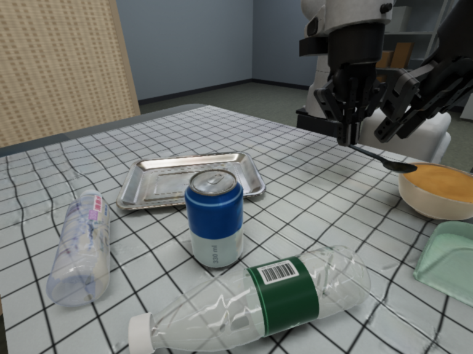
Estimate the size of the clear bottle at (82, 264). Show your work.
Physical size: about 14.5 cm
Edge pixels: (71, 306), (101, 197)
Size in the image = sqrt((101 - 71)^2 + (306 - 197)^2) = 113 px
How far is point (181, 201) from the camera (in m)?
0.396
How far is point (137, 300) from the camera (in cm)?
26.9
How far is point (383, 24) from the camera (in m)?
0.330
